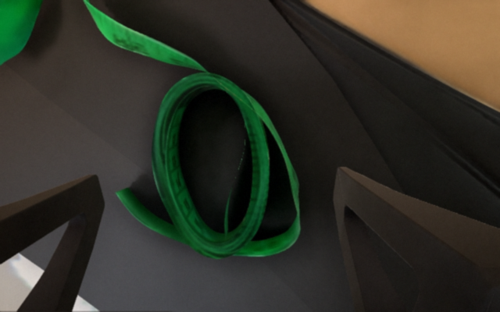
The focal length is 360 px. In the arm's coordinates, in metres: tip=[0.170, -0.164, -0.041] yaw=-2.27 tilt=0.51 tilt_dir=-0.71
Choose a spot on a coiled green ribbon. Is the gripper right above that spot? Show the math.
Coiled green ribbon: at (169, 168)
Going straight down, the gripper lands at: (224, 175)
Offset right in the picture ≈ -0.022 m
Offset up in the picture ≈ 0.005 m
Picture right, in the arm's axes = (cos(yaw), sin(yaw)) = (cos(-2.27), sin(-2.27)) = (-0.644, -0.765)
Picture up, in the arm's axes = (-sin(yaw), cos(yaw)) = (0.765, -0.644)
Move = offset right × picture right + offset up × picture up = -0.022 × (-0.644, -0.765) + 0.005 × (0.765, -0.644) = (0.018, 0.014) m
Goal = tip + move = (0.170, -0.164) + (0.018, 0.014) = (0.188, -0.150) m
Distance to move = √(0.018² + 0.014²) = 0.023 m
Lined up (within 0.02 m)? 0.023 ≥ 0.02, so no
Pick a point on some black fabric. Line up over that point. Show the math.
Black fabric: at (316, 35)
Going straight down, the gripper lands at: (224, 175)
Offset right in the picture ≈ 0.043 m
Offset up in the picture ≈ 0.065 m
Picture right, in the arm's axes = (cos(yaw), sin(yaw)) = (cos(-2.27), sin(-2.27)) = (-0.644, -0.765)
Picture up, in the arm's axes = (-sin(yaw), cos(yaw)) = (0.765, -0.644)
Move = offset right × picture right + offset up × picture up = 0.043 × (-0.644, -0.765) + 0.065 × (0.765, -0.644) = (0.022, -0.075) m
Goal = tip + move = (0.170, -0.164) + (0.022, -0.075) = (0.192, -0.239) m
Distance to move = √(0.022² + (-0.075)²) = 0.078 m
Already lined up (within 0.02 m)? 0.078 ≥ 0.02, so no
